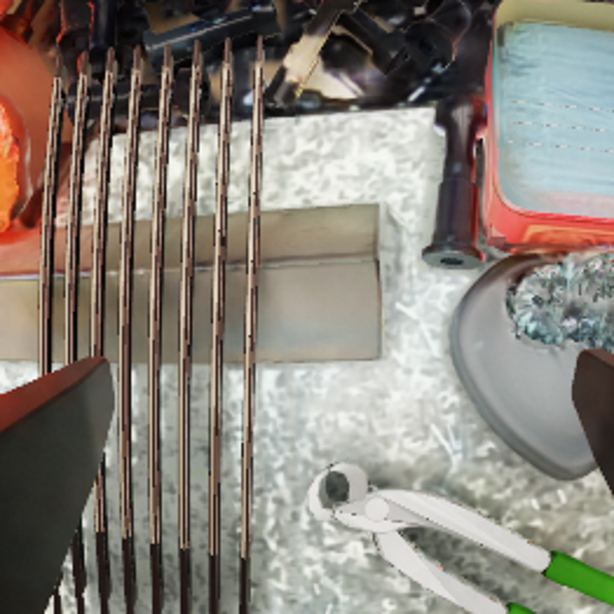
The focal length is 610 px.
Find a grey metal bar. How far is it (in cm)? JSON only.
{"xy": [317, 303], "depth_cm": 23.6}
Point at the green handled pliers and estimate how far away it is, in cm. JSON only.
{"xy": [448, 584], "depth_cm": 20.5}
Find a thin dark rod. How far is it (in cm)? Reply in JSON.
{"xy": [155, 399], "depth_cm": 23.0}
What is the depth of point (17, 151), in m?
0.25
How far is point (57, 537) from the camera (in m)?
0.08
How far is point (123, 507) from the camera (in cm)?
23.0
